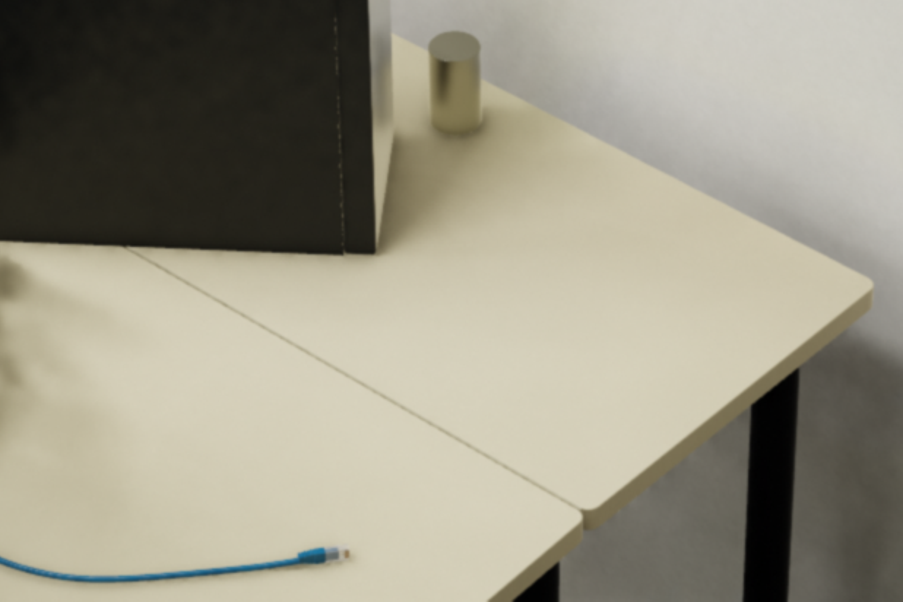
**Tell me if the tin would slide into a 0.02 m opening without touching the sides. (Y/N)**
N.

**How much length does the tin have? [m]**
0.10 m.

**Distance of the tin from the lens? [m]**
3.91 m.

